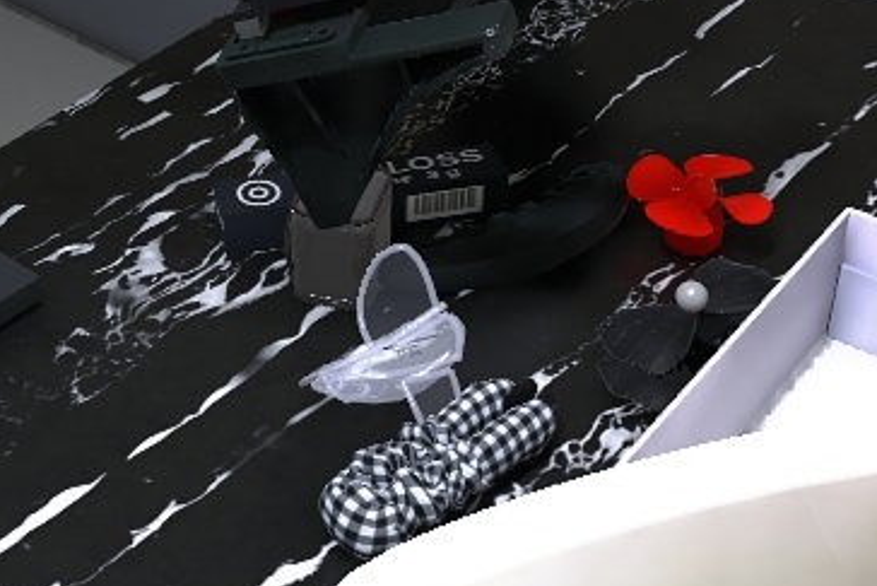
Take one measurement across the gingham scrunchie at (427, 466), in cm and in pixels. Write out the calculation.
True span ≈ 3.2 cm
Edges: (417, 424), (467, 504)
Span in the image = sqrt((467 - 417)^2 + (504 - 424)^2) = 94 px
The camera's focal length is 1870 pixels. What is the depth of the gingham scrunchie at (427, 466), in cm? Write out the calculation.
Distance from the camera = focal length * true span / span in the image = 1870 * 3.2 / 94 = 63.7 cm
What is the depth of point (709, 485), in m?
0.30
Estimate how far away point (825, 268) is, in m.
0.67
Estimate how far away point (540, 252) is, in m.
0.73
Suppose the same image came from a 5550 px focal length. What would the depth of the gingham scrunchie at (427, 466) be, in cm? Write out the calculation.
Distance from the camera = focal length * true span / span in the image = 5550 * 3.2 / 94 = 188.9 cm
